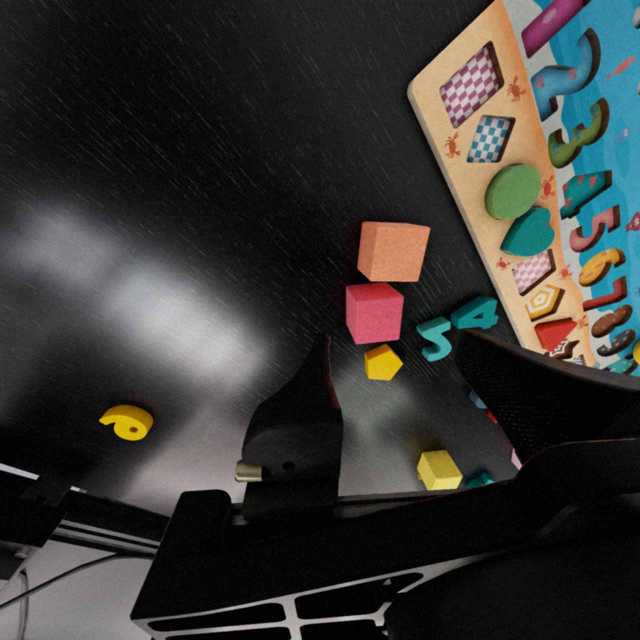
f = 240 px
the orange cube at pixel <400, 250> z distance from camera	6 inches
camera-to-yellow cube at pixel <432, 475> distance	11 inches
the pinkish-red cube at pixel <379, 311> depth from viewpoint	7 inches
the yellow cube at pixel <432, 475> distance from pixel <616, 462>	13 inches
pixel <502, 414> range from camera	4 inches
the orange cube at pixel <400, 250> → pixel <129, 367> length	9 inches
